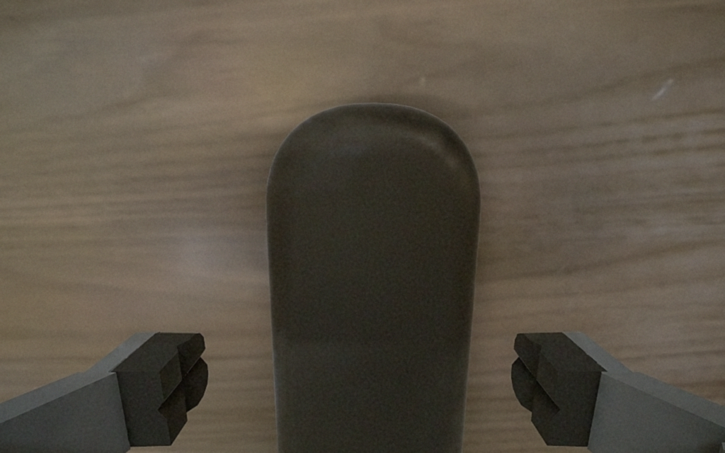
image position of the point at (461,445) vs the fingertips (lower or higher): lower
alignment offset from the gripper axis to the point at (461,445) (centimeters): right by 3.3, down by 4.3
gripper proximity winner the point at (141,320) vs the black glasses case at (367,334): black glasses case
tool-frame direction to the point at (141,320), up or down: down
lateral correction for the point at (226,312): left
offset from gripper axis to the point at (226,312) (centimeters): left by 5.4, down by 1.2
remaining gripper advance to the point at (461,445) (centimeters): 1.4
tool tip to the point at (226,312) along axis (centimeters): 4.5
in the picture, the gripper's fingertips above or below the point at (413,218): below
